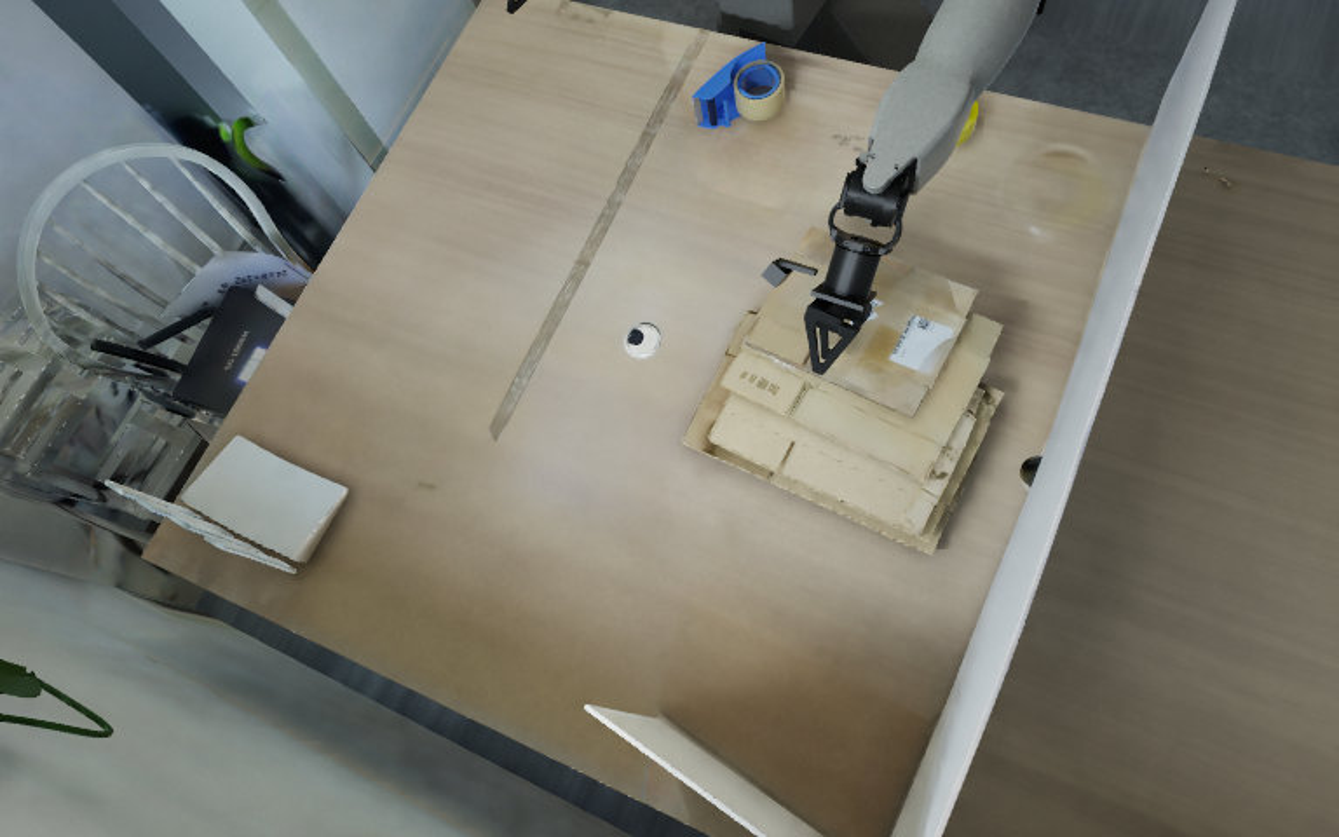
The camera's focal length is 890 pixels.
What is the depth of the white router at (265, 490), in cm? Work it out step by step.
Real span ≈ 13.3 cm
Endpoints: (243, 536), (282, 458)
Apparent span = √((282 - 243)² + (536 - 458)²) = 87 px
Distance from the camera = focal length · real span / apparent span = 890 · 13.3 / 87 = 136.1 cm
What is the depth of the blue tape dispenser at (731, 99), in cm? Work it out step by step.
Real span ≈ 16.3 cm
Endpoints: (695, 121), (782, 69)
Apparent span = √((782 - 695)² + (121 - 69)²) = 101 px
Distance from the camera = focal length · real span / apparent span = 890 · 16.3 / 101 = 143.6 cm
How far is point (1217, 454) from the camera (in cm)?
117.7
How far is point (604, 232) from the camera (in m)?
1.456
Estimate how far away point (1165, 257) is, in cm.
128.8
